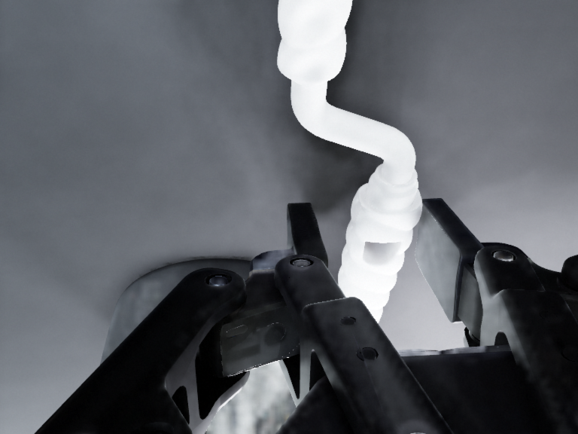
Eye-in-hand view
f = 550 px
1. Find the distance between pixel 575,252 and the camera.
~21 cm
2. Taking 30 cm as the threshold, is pixel 401,279 beyond it from the camera? True or false?
false
3. What's the distance between pixel 575,252 and pixel 500,252?
~10 cm
4. Estimate the camera's range to pixel 576,343.
~9 cm
5. Work out how far pixel 86,123 is from the camera's viewpoint.
~16 cm
